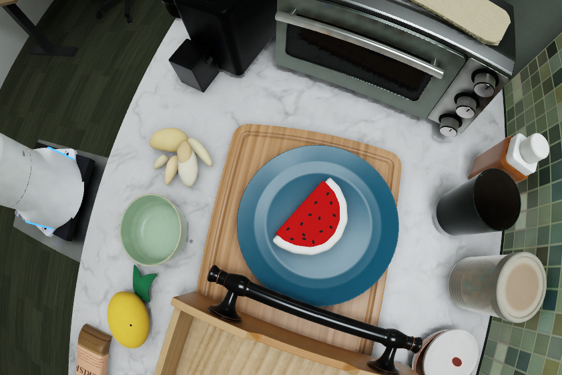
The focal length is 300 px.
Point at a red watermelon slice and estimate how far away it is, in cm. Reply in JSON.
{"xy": [298, 231], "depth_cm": 44.1}
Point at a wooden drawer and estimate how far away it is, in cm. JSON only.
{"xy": [228, 363], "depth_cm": 40.6}
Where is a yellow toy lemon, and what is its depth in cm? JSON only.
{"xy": [123, 312], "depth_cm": 38.0}
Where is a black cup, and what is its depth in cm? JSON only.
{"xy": [497, 207], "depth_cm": 44.2}
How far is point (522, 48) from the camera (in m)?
0.517
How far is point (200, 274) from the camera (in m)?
0.450
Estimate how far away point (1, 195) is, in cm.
28.0
